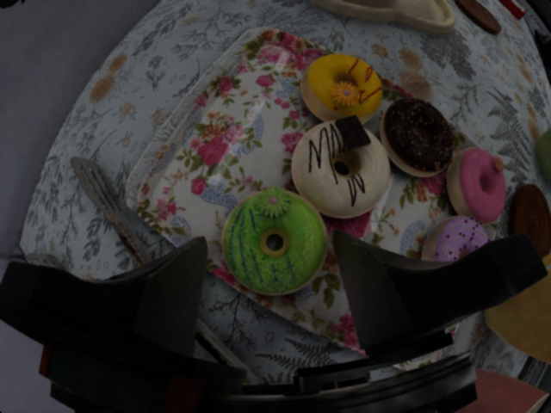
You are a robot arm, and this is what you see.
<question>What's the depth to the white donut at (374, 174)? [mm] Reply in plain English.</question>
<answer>It's roughly 145mm from the lens.</answer>
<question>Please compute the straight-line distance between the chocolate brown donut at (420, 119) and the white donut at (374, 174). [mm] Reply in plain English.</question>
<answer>roughly 72mm</answer>
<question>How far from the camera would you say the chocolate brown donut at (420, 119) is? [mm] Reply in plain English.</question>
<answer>About 156mm from the camera.</answer>
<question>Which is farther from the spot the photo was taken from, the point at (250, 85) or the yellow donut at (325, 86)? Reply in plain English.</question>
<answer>It's the point at (250, 85).</answer>
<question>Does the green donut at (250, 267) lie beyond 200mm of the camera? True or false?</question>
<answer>false</answer>
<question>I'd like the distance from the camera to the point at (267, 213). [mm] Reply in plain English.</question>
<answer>Roughly 139mm.</answer>
